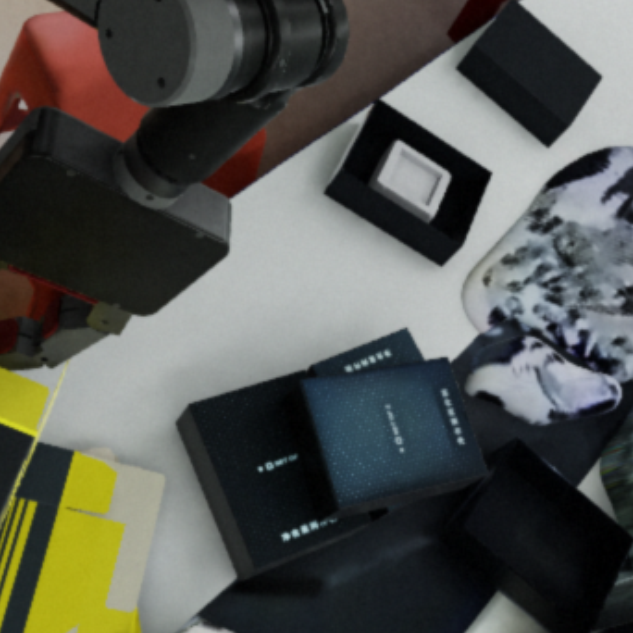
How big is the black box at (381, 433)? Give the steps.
Physical size ≈ 17.6 cm
Edges: (298, 455), (466, 412)
Size in pixels = sqrt((466 - 298)^2 + (455 - 412)^2) = 173 px
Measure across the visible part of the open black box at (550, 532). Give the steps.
Physical size ≈ 14.4 cm
Edges: (500, 592), (583, 494)
Size in pixels = sqrt((583 - 500)^2 + (592 - 494)^2) = 128 px
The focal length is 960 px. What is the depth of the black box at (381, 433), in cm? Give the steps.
Distance from the camera = focal length * physical size / size in pixels = 960 * 17.6 / 173 = 97.7 cm
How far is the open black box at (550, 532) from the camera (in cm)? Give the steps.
Distance from the camera = focal length * physical size / size in pixels = 960 * 14.4 / 128 = 108.0 cm
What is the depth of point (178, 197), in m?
0.600
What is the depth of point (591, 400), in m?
1.156
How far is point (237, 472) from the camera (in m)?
0.896
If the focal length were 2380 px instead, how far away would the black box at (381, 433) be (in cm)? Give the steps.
Distance from the camera = focal length * physical size / size in pixels = 2380 * 17.6 / 173 = 242.1 cm
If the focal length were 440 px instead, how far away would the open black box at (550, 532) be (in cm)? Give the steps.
Distance from the camera = focal length * physical size / size in pixels = 440 * 14.4 / 128 = 49.5 cm
